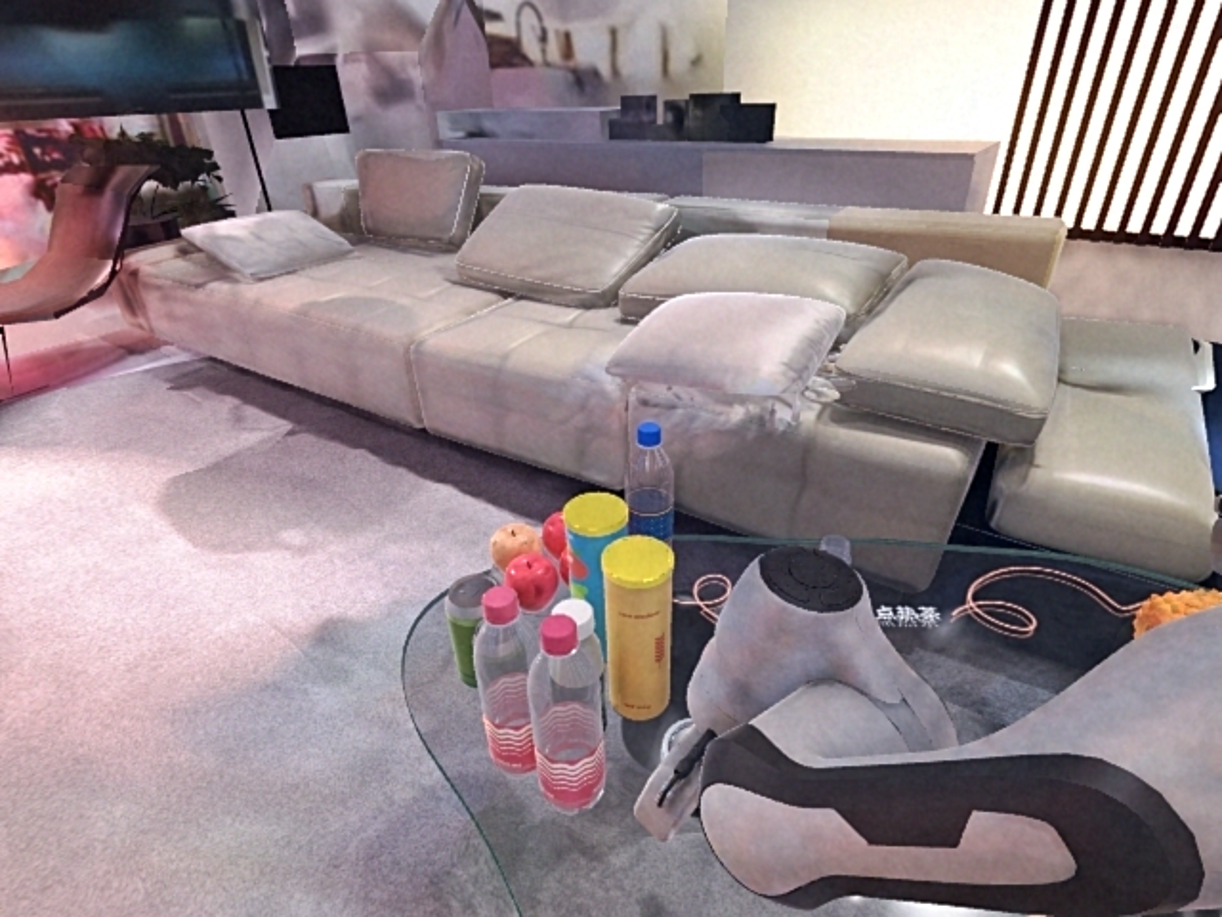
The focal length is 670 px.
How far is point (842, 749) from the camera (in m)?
0.387
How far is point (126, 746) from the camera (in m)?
1.167
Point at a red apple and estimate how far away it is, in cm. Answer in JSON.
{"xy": [541, 570], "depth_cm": 83.8}
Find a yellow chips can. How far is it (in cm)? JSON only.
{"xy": [642, 661], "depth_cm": 68.0}
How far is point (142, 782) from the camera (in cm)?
110.5
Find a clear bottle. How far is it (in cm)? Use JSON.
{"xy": [569, 765], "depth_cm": 58.7}
